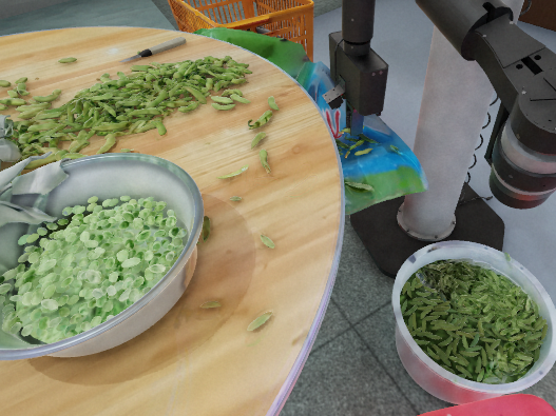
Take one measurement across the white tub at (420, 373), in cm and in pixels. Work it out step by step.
Real span ≈ 40.5 cm
Edge pixels: (395, 335), (551, 301)
Span in the image = √((551 - 395)² + (335 - 301)²) = 160 px
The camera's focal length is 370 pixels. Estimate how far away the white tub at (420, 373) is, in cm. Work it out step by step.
Distance from the camera = focal length × real span / span in the image = 370 × 40.5 / 160 = 93.7 cm
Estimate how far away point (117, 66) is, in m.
0.76
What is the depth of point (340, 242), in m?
0.45
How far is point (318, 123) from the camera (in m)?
0.61
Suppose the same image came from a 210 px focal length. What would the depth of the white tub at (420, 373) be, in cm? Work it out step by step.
Distance from the camera = focal length × real span / span in the image = 210 × 40.5 / 160 = 53.2 cm
